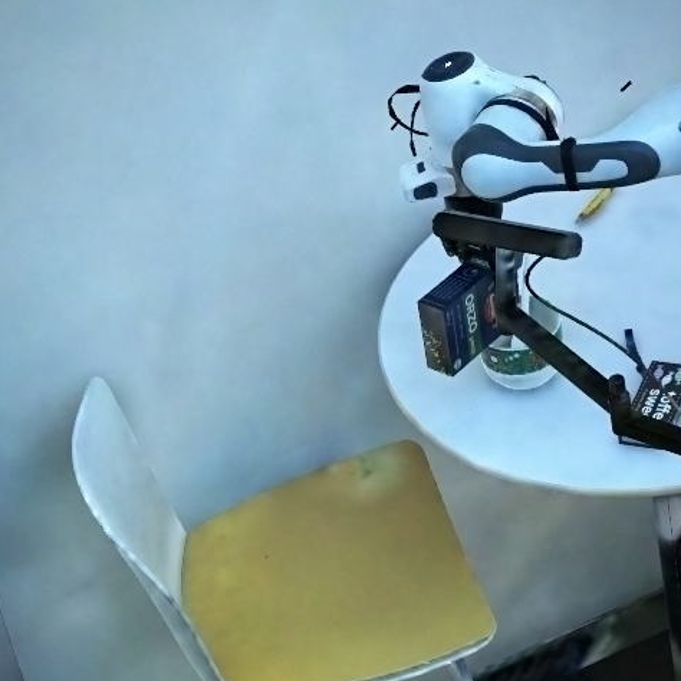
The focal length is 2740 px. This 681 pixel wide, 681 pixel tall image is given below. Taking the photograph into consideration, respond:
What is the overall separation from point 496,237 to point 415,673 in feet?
2.742

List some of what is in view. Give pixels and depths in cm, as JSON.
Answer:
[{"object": "seat", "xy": [316, 546], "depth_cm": 404.2}, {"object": "open dark blue box", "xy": [450, 308], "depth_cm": 354.1}]

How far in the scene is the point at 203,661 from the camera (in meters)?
3.767

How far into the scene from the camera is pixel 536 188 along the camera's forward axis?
333.3 centimetres

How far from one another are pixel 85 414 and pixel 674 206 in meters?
0.925

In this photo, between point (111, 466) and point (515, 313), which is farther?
point (111, 466)

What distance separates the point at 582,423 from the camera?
3711 mm

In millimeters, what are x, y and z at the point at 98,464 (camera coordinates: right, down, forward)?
(-343, 176, 3872)

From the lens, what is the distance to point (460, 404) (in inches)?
148.86

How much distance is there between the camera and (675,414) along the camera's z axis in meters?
3.667

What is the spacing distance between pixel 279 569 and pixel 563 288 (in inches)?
23.17

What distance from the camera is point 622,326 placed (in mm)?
3856

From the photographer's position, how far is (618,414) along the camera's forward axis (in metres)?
3.093

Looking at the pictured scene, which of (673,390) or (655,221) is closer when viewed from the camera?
(673,390)

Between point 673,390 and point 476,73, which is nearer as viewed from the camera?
point 476,73

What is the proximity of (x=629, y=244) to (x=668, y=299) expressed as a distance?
145mm

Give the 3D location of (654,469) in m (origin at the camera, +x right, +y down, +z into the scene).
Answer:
(0.415, 0.170, 3.617)

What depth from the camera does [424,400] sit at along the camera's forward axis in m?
3.800
